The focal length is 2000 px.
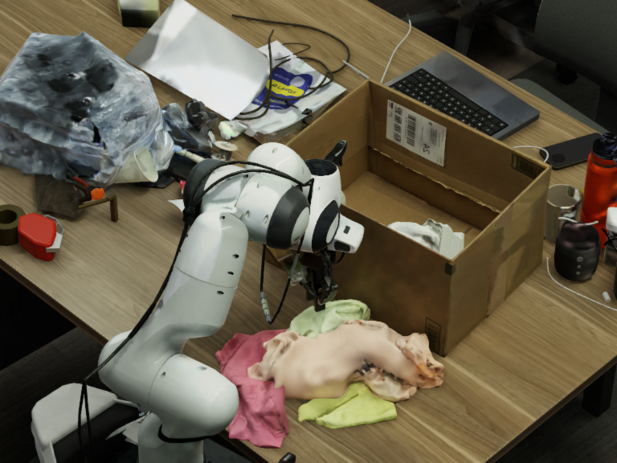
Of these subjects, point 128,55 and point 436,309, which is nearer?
point 436,309

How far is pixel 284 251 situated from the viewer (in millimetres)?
3825

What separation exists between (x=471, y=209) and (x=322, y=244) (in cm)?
60.4

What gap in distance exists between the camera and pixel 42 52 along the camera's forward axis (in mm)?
4463

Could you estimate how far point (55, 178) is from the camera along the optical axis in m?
4.340

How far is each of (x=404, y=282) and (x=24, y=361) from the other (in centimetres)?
133.9

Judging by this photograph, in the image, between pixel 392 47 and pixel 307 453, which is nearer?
pixel 307 453

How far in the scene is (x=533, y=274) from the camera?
415.5 centimetres

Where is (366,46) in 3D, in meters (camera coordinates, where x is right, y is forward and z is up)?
(0.138, 4.738, 0.438)

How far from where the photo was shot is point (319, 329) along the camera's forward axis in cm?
397.2

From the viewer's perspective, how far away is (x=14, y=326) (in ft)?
16.415

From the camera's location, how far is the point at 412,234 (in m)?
4.032

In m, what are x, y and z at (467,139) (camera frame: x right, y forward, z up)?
(0.327, 4.106, 0.188)

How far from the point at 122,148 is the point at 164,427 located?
101.3 cm

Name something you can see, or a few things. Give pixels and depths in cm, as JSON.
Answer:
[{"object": "white cup", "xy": [134, 169], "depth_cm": 427.7}, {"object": "red case", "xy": [26, 229], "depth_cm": 417.0}, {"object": "peach cloth", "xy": [310, 359], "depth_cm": 387.1}, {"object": "large white sheet", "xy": [189, 43], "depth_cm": 456.5}, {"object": "crumpled plastic bag", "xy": [89, 112], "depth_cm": 421.0}]

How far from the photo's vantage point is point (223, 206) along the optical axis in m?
3.307

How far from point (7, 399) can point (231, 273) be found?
168.9cm

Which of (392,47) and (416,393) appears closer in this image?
(416,393)
